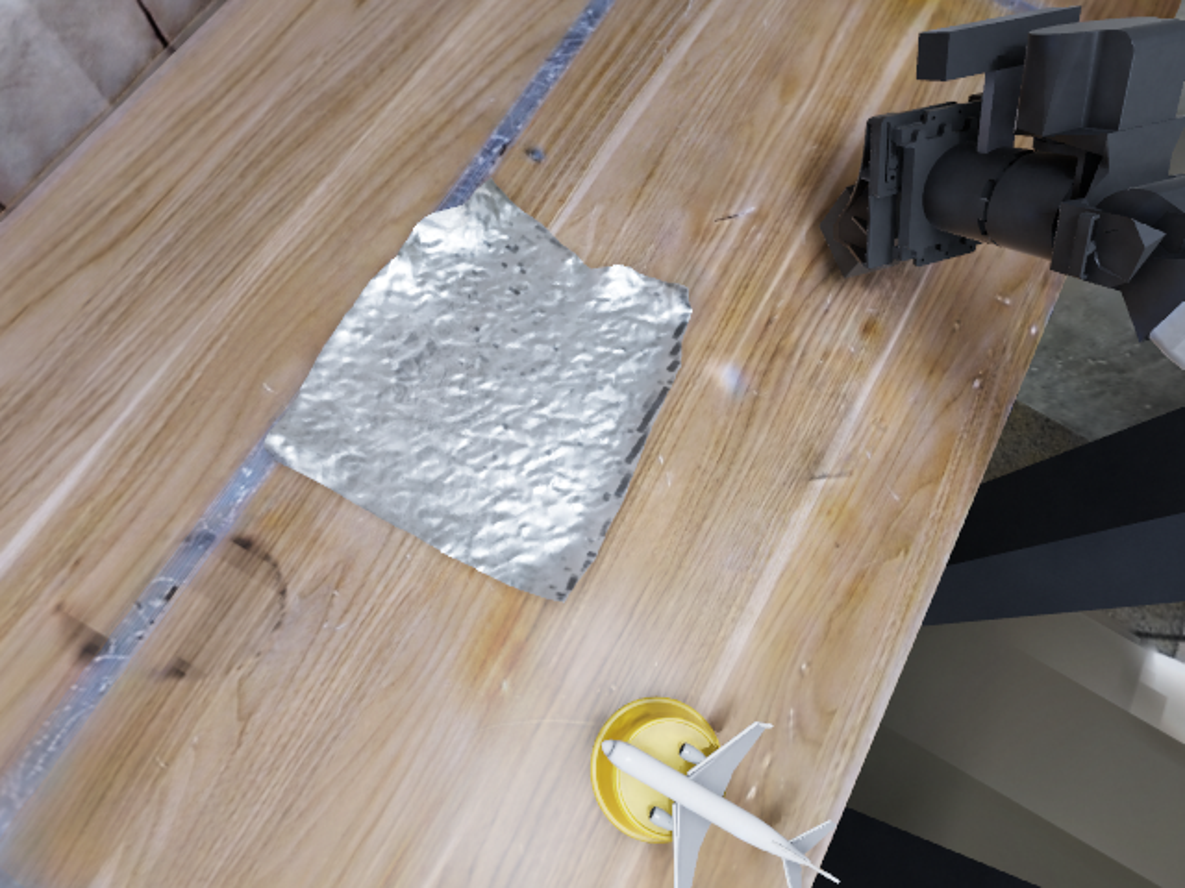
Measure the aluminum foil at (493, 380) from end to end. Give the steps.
Actual size ≈ 24.3 cm
Endpoints: (354, 303), (638, 461)
Apparent size = sqrt((638 - 354)^2 + (461 - 303)^2) = 325 px
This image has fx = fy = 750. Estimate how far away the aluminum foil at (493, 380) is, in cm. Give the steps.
Distance = focal length * actual size / apparent size = 750 * 24.3 / 325 = 56.1 cm
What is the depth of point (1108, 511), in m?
0.80
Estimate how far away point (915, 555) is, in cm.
56.0
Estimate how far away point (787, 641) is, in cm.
53.1
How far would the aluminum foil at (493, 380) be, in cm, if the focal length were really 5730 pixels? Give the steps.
Distance = focal length * actual size / apparent size = 5730 * 24.3 / 325 = 428.4 cm
